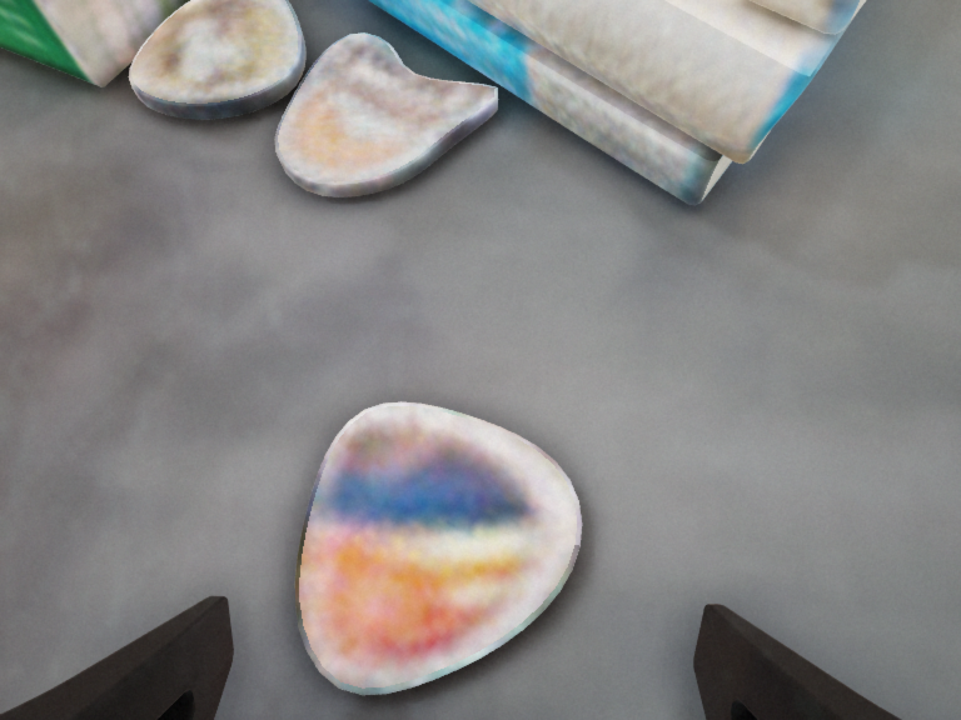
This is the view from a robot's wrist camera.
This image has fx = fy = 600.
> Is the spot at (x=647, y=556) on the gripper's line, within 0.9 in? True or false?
false
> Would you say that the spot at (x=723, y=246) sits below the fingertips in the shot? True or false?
False.
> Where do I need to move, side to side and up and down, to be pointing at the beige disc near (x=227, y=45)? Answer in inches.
Pointing the fingers straight at the beige disc near (x=227, y=45) calls for a shift of 3.4 in left and 4.5 in up.
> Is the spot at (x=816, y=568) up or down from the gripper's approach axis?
In the gripper's own frame, pointing straight at the spot at (x=816, y=568) requires the gripper to move down.
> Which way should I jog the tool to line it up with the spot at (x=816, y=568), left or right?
For alignment with the spot at (x=816, y=568), the direction of travel is right.
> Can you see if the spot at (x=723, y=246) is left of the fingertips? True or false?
false
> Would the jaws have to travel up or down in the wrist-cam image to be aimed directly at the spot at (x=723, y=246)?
To point straight at the spot at (x=723, y=246), the robot's hand shifts in its camera picture up.
